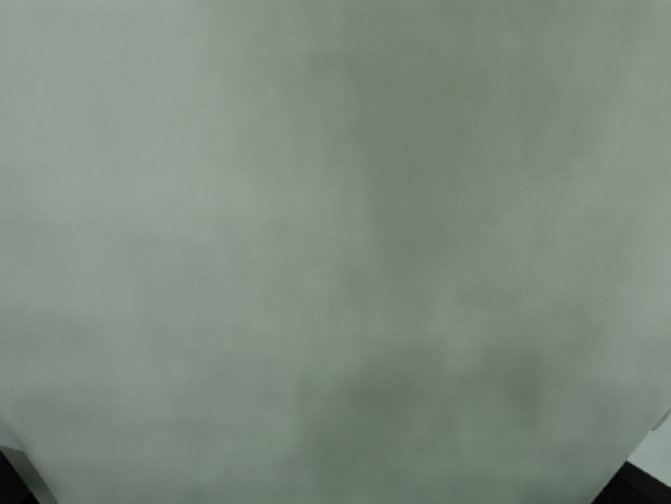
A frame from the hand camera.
1. From where this photo was taken, how far away is point (582, 399)?
2.2 in.
2. Which has the larger distance to the camera, point (282, 275) or point (212, 483)?
Point (212, 483).
3. Report the depth value at point (273, 490).
2.6 in.
4. Along the viewing direction, how far away is point (77, 399)?
2.0 in.
